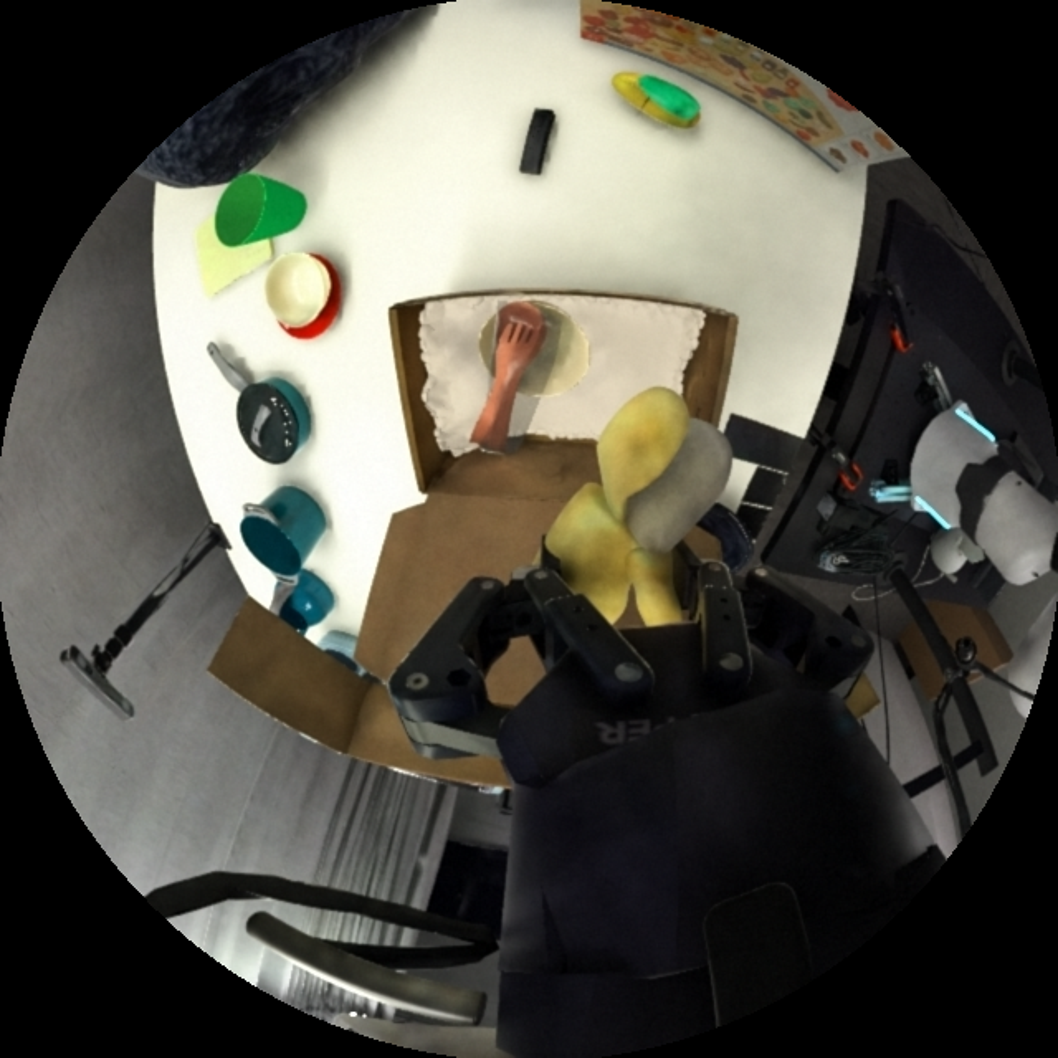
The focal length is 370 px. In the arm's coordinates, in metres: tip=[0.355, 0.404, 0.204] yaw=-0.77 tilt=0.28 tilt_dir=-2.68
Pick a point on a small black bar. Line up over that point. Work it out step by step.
Small black bar: pixel (536, 126)
Going straight down, the gripper lands at: (594, 412)
Offset right in the picture ≈ -0.044 m
Offset up in the picture ≈ 0.275 m
Picture right, in the arm's axes = (cos(yaw), sin(yaw)) = (cos(-0.77), sin(-0.77)) = (0.718, -0.696)
Picture up, in the arm's axes = (-sin(yaw), cos(yaw)) = (0.696, 0.718)
Move = offset right × picture right + offset up × picture up = -0.044 × (0.718, -0.696) + 0.275 × (0.696, 0.718) = (0.160, 0.228) m
Target = tip + move = (0.355, 0.404) + (0.160, 0.228) = (0.515, 0.632) m
Distance to move = √(0.160² + 0.228²) = 0.279 m
Lined up already (within 0.02 m)? 0.279 ≥ 0.02, so no
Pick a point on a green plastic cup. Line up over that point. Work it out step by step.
Green plastic cup: pixel (276, 200)
Going straight down, the gripper lands at: (594, 412)
Offset right in the picture ≈ -0.276 m
Offset up in the picture ≈ 0.252 m
Picture right, in the arm's axes = (cos(yaw), sin(yaw)) = (cos(-0.77), sin(-0.77)) = (0.718, -0.696)
Picture up, in the arm's axes = (-sin(yaw), cos(yaw)) = (0.696, 0.718)
Move = offset right × picture right + offset up × picture up = -0.276 × (0.718, -0.696) + 0.252 × (0.696, 0.718) = (-0.023, 0.373) m
Target = tip + move = (0.355, 0.404) + (-0.023, 0.373) = (0.332, 0.777) m
Distance to move = √((-0.023)² + 0.373²) = 0.374 m
Lined up already (within 0.02 m)? 0.374 ≥ 0.02, so no
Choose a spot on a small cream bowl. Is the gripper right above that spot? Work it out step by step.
Small cream bowl: pixel (291, 286)
Going straight down, the gripper lands at: (594, 412)
Offset right in the picture ≈ -0.313 m
Offset up in the picture ≈ 0.165 m
Picture right, in the arm's axes = (cos(yaw), sin(yaw)) = (cos(-0.77), sin(-0.77)) = (0.718, -0.696)
Picture up, in the arm's axes = (-sin(yaw), cos(yaw)) = (0.696, 0.718)
Move = offset right × picture right + offset up × picture up = -0.313 × (0.718, -0.696) + 0.165 × (0.696, 0.718) = (-0.110, 0.336) m
Target = tip + move = (0.355, 0.404) + (-0.110, 0.336) = (0.245, 0.740) m
Distance to move = √((-0.110)² + 0.336²) = 0.354 m
Lined up (within 0.02 m)? 0.354 ≥ 0.02, so no
